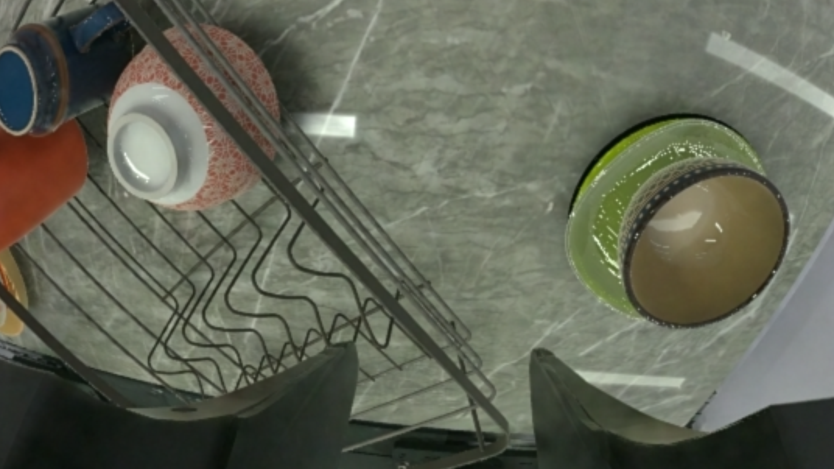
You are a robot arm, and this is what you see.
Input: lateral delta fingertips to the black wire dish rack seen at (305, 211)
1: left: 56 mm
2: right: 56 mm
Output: 1
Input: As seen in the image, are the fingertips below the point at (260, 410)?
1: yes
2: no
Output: 2
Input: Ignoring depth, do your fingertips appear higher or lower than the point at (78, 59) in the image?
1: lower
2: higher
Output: 1
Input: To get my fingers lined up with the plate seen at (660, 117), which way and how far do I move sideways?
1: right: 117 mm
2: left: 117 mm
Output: 1
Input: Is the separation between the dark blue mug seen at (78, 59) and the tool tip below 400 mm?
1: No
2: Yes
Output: 2
